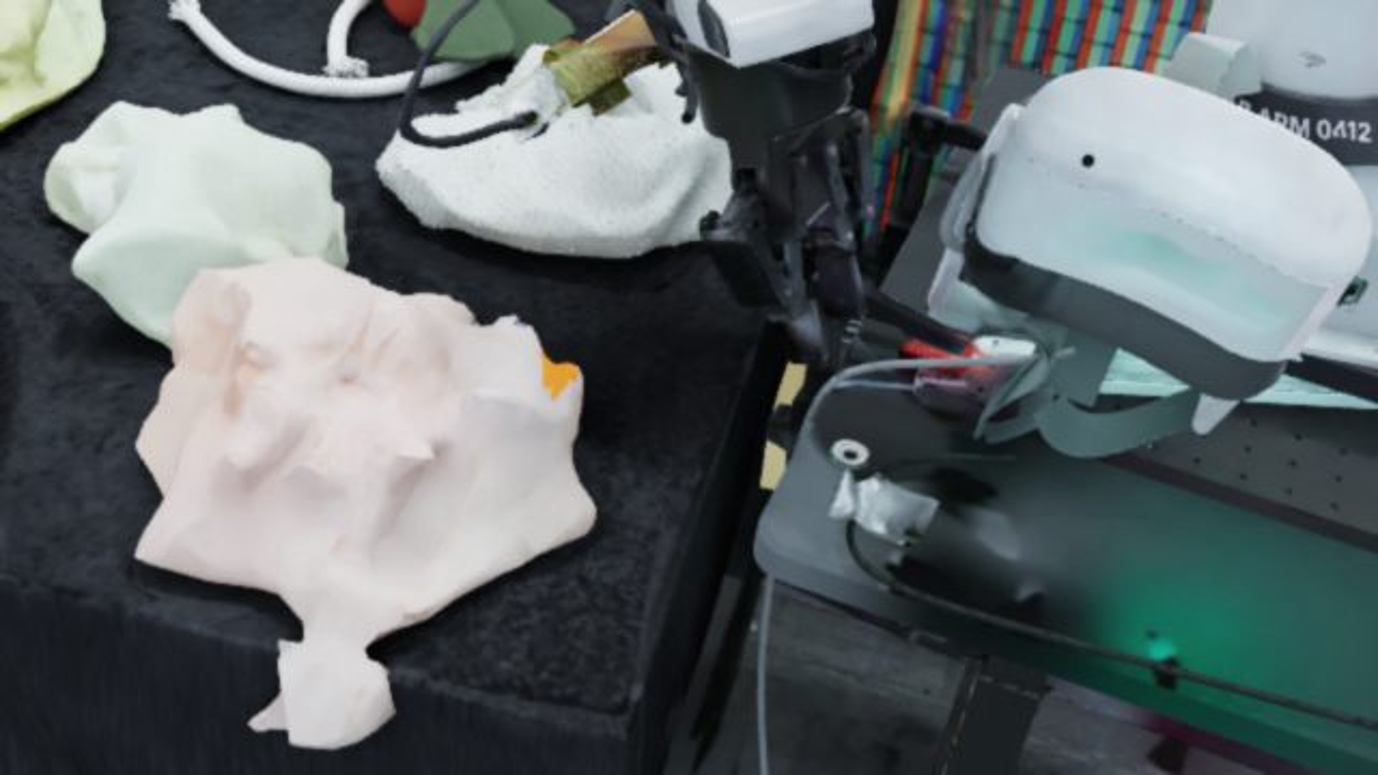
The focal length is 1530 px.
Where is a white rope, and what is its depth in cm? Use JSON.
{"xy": [332, 87], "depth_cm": 100.2}
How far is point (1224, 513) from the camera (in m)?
0.84
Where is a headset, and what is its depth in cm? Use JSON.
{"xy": [1200, 209], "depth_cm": 66.9}
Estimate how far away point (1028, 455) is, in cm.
85.9
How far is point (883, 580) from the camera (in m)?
0.77
